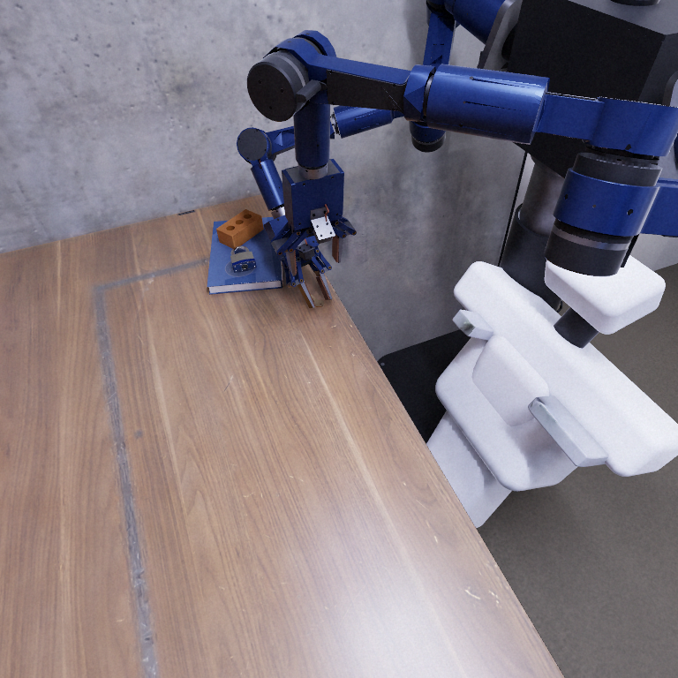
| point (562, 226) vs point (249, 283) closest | point (562, 226) |
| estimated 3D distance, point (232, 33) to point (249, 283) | 54 centimetres |
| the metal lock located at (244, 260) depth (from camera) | 105 centimetres |
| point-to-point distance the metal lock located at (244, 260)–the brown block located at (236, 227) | 11 centimetres |
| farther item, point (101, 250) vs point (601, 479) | point (601, 479) |
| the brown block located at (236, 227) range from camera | 112 centimetres |
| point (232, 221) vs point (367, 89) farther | point (232, 221) |
